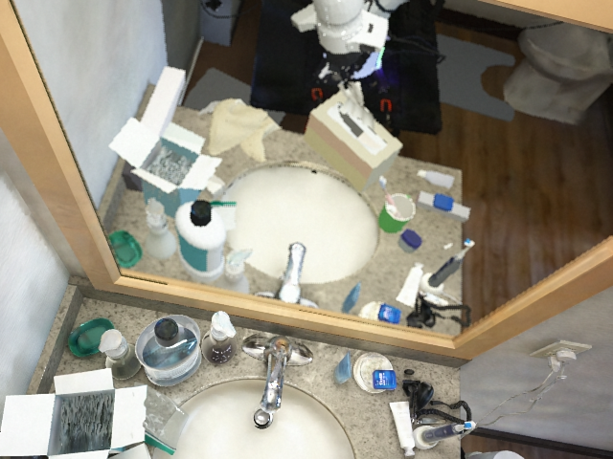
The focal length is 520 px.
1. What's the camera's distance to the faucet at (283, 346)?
1073 mm
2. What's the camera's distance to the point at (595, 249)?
693 mm
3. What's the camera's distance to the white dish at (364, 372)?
1177 mm
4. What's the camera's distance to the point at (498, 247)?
726 mm
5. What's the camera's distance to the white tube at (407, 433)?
1113 mm
